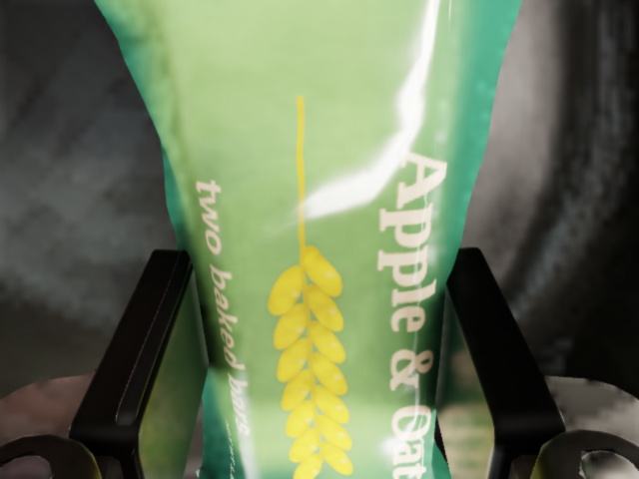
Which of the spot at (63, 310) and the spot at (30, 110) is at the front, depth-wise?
The spot at (30, 110).
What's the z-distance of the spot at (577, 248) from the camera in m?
0.146 m.
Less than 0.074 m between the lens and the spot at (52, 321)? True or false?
False.
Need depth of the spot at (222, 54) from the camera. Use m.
0.061 m.
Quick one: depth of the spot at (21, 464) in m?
0.050 m.
